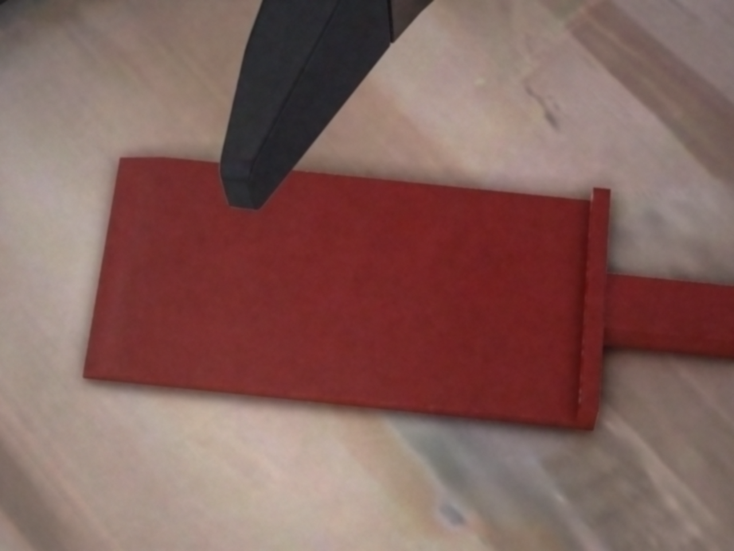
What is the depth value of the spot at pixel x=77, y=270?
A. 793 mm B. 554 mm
B
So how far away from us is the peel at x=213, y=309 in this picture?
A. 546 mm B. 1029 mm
A
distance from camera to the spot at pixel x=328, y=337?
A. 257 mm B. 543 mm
B
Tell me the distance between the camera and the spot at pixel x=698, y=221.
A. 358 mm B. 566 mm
B
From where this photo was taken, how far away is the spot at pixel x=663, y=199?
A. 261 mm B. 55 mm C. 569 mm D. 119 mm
C
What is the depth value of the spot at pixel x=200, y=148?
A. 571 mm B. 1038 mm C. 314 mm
A
